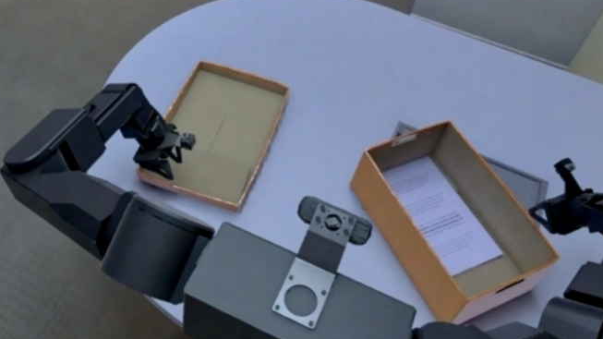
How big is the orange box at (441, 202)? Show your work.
Real span ≈ 41.5 cm
Endpoints: (399, 136), (506, 301)
Span in the image = √((506 - 399)² + (301 - 136)²) = 197 px
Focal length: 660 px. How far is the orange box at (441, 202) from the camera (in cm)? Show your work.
Depth = focal length × real span / span in the image = 660 × 41.5 / 197 = 139.0 cm
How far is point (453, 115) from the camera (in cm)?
180.0
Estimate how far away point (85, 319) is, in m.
2.06
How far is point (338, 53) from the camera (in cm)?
192.4
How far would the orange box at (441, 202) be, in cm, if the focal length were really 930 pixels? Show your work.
Depth = focal length × real span / span in the image = 930 × 41.5 / 197 = 195.9 cm
